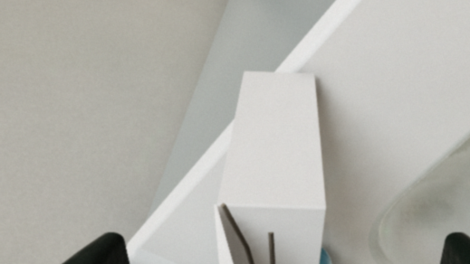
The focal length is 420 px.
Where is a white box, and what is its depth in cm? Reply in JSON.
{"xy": [267, 128], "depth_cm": 16.4}
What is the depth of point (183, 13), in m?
0.629
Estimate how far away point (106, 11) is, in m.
0.506
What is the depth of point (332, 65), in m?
0.202
